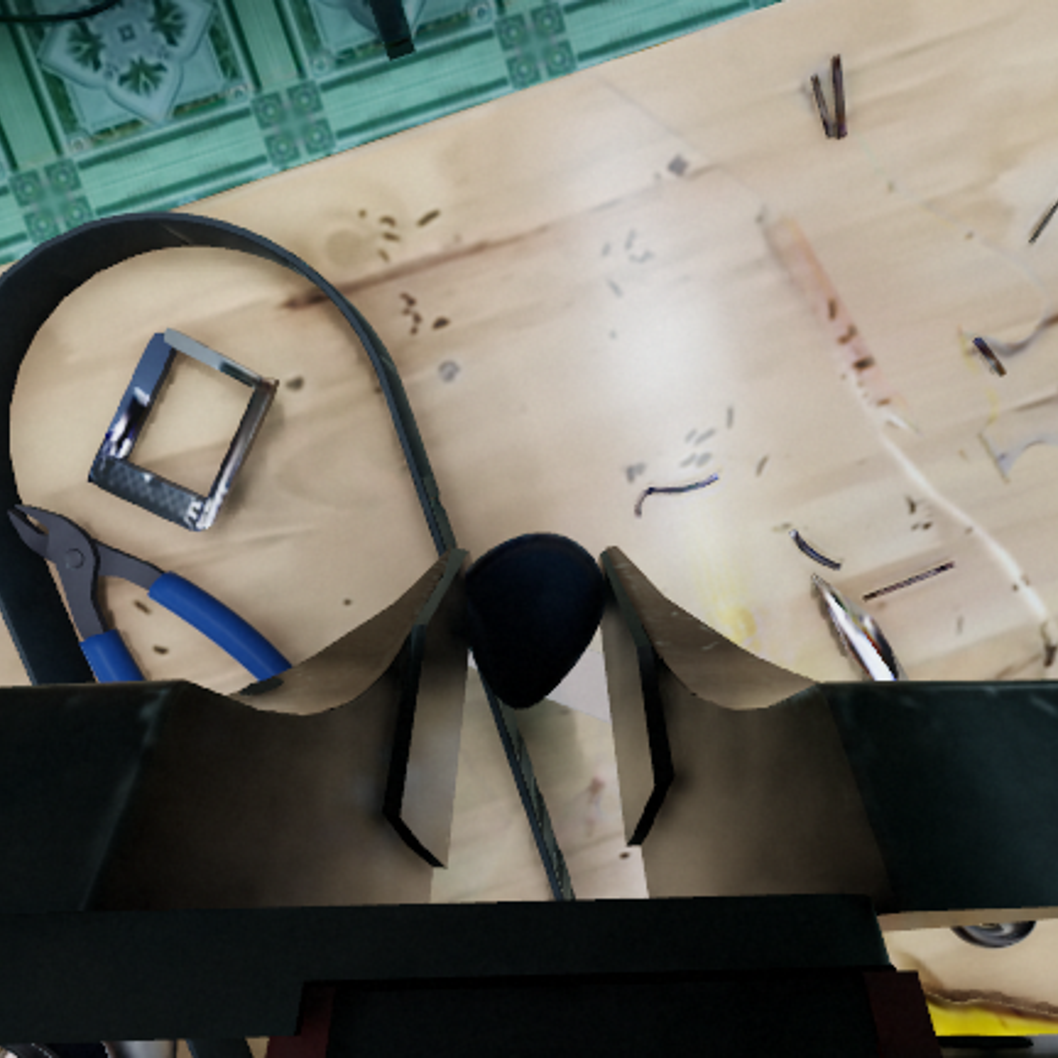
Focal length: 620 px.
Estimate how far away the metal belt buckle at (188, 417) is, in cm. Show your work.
Actual span: about 5.9 cm
Opposite edges: (147, 509), (219, 352)
Span in pixels = sqrt((219 - 147)^2 + (509 - 352)^2) = 173 px
Depth = focal length * actual span / span in pixels = 620 * 5.9 / 173 = 21.1 cm
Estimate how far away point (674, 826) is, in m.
0.09
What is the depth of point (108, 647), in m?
0.21
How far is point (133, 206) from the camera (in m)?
0.71
